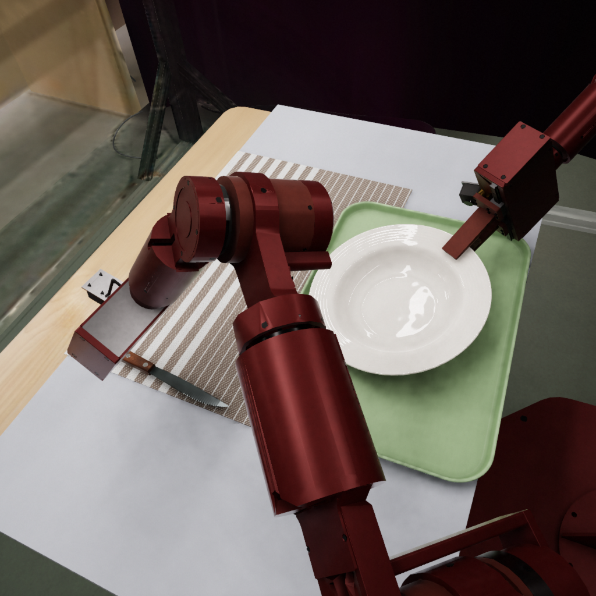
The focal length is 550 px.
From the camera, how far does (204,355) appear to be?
67.3 centimetres

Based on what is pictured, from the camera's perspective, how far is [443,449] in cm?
57.6

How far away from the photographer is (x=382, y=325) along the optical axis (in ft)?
2.196

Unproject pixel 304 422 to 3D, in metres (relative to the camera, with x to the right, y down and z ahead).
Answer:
(0.004, 0.067, 0.296)

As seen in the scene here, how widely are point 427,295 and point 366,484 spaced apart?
0.420 metres

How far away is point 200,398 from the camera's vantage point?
0.627 m

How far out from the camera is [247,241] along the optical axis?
36.3cm

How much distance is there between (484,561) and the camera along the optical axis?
31.9 cm

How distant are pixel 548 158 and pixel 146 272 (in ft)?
1.522

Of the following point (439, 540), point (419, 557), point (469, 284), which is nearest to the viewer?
point (419, 557)

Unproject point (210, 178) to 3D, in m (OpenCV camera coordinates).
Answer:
(-0.058, -0.079, 0.363)

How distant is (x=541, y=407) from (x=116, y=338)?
91.2 centimetres

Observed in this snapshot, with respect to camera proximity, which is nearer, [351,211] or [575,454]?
[351,211]

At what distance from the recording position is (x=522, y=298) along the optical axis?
683mm

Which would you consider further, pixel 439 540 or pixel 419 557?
pixel 439 540

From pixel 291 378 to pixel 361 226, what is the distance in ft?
1.714

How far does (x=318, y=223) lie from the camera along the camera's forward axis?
38.3 centimetres

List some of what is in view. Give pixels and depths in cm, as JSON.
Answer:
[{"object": "knife", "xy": [147, 369], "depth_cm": 65.1}]
